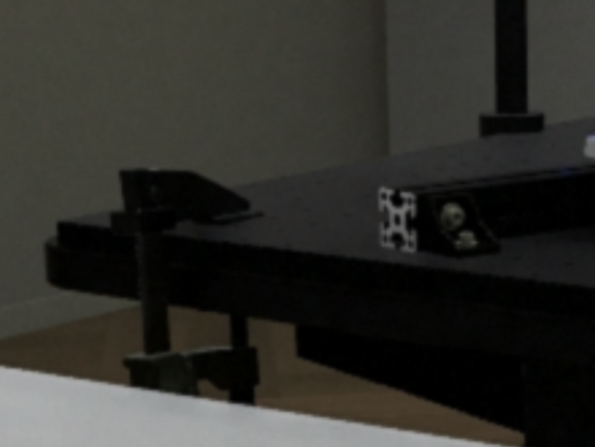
Which sits in front relative to the camera, the spot at (20, 440) or the spot at (474, 391)?
Answer:
The spot at (20, 440) is closest.
Which sits in front relative to the camera, the spot at (561, 434) or the spot at (304, 182)?
Answer:
The spot at (561, 434) is closest.
Which sits in front relative to the camera, the spot at (285, 188) or the spot at (585, 421)?
Answer:
The spot at (585, 421) is closest.
The spot at (585, 421) and the spot at (285, 188): distance (centimetres)? A rough figure will do.
Answer:
It's about 30 centimetres.
Camera-to-spot at (580, 361) range (centimetres)? A rough figure will do.
Answer:
Maybe 82 centimetres.
